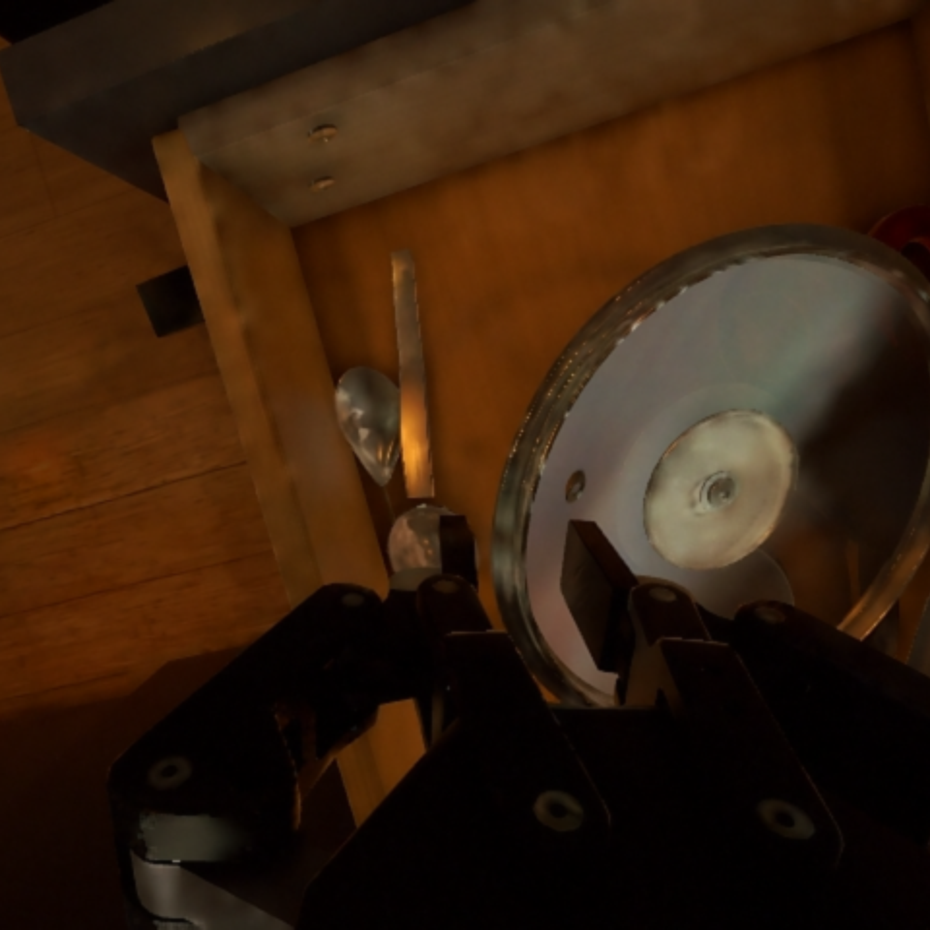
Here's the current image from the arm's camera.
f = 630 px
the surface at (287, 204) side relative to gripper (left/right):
Left.
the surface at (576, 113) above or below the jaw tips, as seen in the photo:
Above.
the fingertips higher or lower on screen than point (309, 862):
Higher.
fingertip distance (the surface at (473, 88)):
13.9 centimeters.
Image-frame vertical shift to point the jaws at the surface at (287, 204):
Up.
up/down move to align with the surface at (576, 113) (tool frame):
12.6 centimeters up.
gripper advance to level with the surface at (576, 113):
10.5 centimeters.
